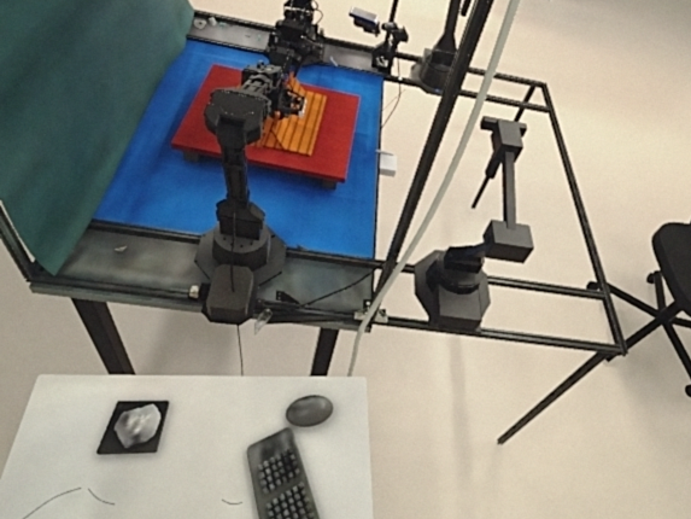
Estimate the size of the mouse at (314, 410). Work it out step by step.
Real size ≈ 9.6 cm
Endpoints: (286, 410), (332, 410)
Apparent size = 332 - 286 = 46 px
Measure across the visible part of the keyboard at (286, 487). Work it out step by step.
Real size ≈ 10.2 cm
Endpoints: (254, 498), (308, 481)
Apparent size = sqrt((308 - 254)^2 + (498 - 481)^2) = 57 px
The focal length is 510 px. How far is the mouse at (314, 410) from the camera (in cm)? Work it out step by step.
Depth = focal length * real size / apparent size = 510 * 9.6 / 46 = 106.4 cm
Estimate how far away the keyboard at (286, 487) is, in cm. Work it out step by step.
Depth = focal length * real size / apparent size = 510 * 10.2 / 57 = 91.3 cm
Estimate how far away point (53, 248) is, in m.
1.110
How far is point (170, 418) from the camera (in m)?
1.009
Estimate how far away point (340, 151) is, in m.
1.465
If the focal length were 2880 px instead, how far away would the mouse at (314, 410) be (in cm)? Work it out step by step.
Depth = focal length * real size / apparent size = 2880 * 9.6 / 46 = 601.0 cm
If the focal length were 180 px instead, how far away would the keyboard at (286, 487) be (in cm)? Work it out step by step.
Depth = focal length * real size / apparent size = 180 * 10.2 / 57 = 32.2 cm
